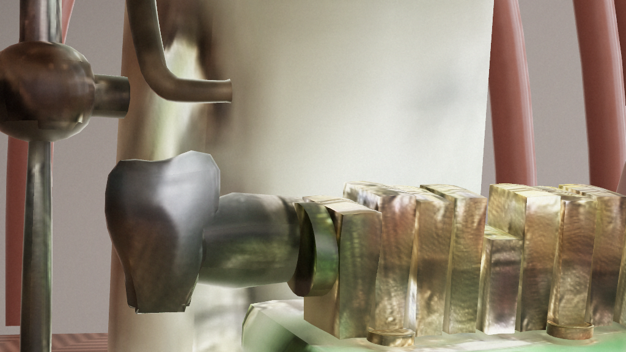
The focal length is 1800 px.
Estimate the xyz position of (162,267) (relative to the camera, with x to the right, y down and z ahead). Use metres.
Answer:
(-0.042, 0.026, 0.506)

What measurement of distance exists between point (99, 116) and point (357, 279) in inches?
3.89

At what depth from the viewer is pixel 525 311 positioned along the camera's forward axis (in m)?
0.540

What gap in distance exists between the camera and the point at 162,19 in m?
0.621

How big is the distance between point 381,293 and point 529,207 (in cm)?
5.3

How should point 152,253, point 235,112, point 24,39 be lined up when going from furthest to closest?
point 235,112 → point 24,39 → point 152,253

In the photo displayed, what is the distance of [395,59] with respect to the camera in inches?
23.91

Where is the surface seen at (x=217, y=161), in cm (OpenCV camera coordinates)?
(-3.1, -0.5, 58.9)

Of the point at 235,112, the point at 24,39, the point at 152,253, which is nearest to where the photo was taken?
the point at 152,253

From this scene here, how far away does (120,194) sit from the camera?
498 mm

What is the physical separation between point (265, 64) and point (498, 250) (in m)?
0.109

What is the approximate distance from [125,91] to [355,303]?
99 mm

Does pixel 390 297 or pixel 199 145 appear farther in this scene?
pixel 199 145

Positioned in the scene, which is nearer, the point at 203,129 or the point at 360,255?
the point at 360,255

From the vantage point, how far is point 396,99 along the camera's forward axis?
0.610 metres

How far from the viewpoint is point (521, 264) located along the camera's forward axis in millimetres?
538

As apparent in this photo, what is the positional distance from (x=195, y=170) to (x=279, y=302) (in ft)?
0.247

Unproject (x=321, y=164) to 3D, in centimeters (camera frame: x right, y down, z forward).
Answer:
(0.3, -0.4, 60.2)

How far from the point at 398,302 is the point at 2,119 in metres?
0.129

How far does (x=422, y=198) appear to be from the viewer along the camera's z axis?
0.522 m

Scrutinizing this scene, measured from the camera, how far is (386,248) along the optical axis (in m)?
0.517

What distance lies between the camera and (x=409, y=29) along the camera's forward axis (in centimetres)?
60.8

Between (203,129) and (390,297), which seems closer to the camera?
(390,297)
